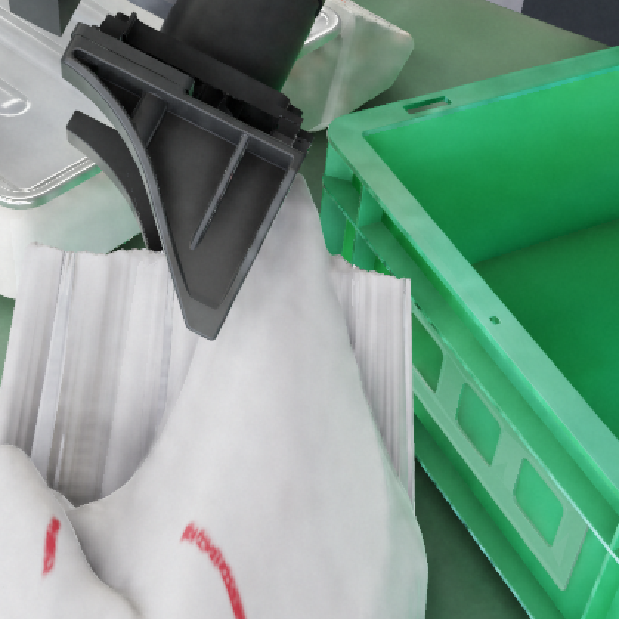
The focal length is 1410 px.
the point at (365,551) distance from lens	0.550 m.
farther from lens, the point at (79,325) or the point at (421,108)	The point at (421,108).
range the point at (79,325) to the point at (421,108)	0.359 m.
larger camera distance the point at (126,207) or the point at (461,342)	The point at (126,207).
depth reading for the point at (40,371)	0.599 m.
depth to the point at (443,179)	0.719 m.
